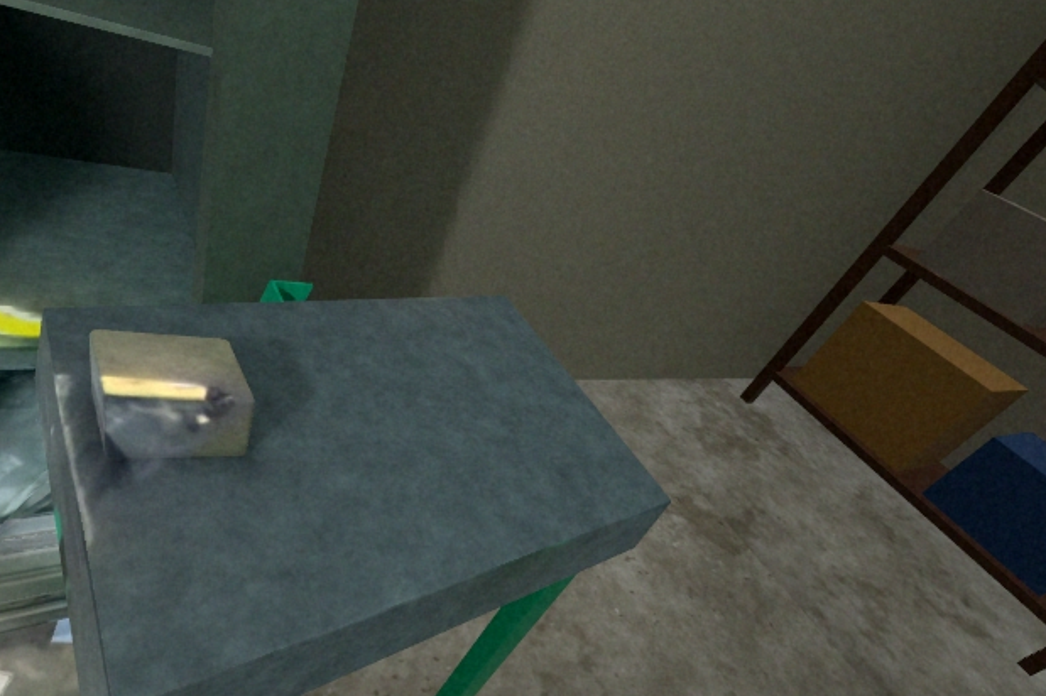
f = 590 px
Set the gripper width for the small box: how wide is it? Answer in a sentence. Edge to edge, the small box spans 0.076 m.
